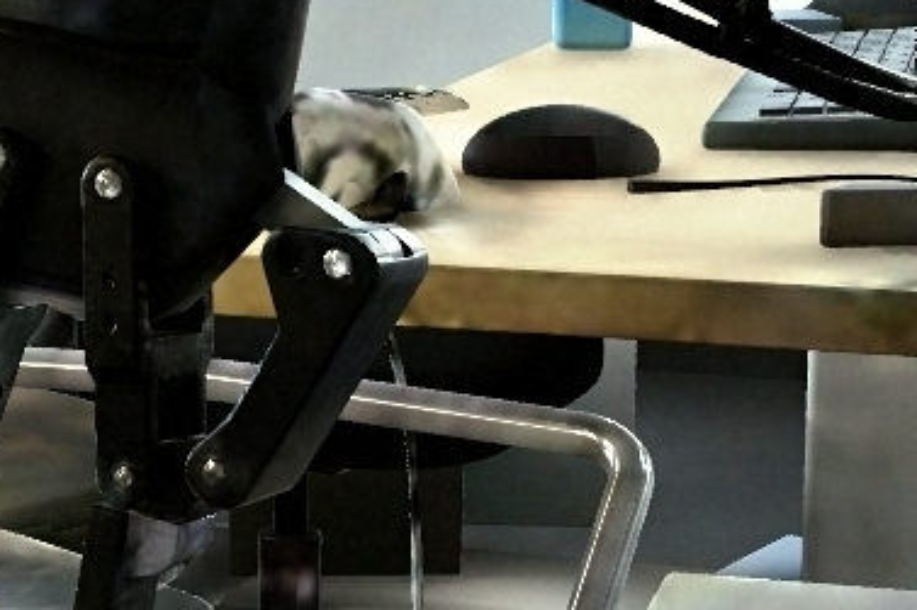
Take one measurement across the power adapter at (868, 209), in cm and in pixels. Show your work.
Real size ≈ 3.1 cm
Opposite edges: (868, 182), (868, 247)
Size in pixels = 247 - 182 = 65 px
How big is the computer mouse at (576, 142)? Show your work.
Real size ≈ 10.2 cm
Opposite edges: (467, 142), (653, 142)
Size in pixels = 653 - 467 = 186 px
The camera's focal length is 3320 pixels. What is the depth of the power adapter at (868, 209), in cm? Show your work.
Depth = focal length · real size / size in pixels = 3320 · 3.1 / 65 = 158.3 cm
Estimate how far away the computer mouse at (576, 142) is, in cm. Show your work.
Depth = focal length · real size / size in pixels = 3320 · 10.2 / 186 = 182.1 cm
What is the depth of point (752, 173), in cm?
181.6
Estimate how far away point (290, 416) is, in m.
0.620
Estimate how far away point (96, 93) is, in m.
0.636
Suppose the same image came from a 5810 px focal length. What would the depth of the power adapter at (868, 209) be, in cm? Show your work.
Depth = focal length · real size / size in pixels = 5810 · 3.1 / 65 = 277.1 cm
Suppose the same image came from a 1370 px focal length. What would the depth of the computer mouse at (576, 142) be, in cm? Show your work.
Depth = focal length · real size / size in pixels = 1370 · 10.2 / 186 = 75.1 cm
